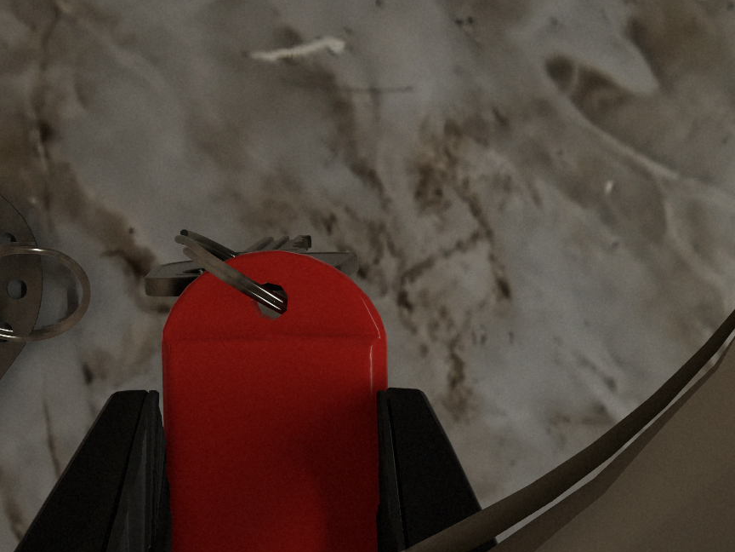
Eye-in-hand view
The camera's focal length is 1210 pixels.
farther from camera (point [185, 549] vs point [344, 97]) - point [344, 97]
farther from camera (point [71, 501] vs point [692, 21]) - point [692, 21]
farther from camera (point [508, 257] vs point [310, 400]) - point [508, 257]
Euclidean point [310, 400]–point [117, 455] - 2.1 cm
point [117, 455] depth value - 10.0 cm
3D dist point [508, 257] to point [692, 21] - 5.7 cm
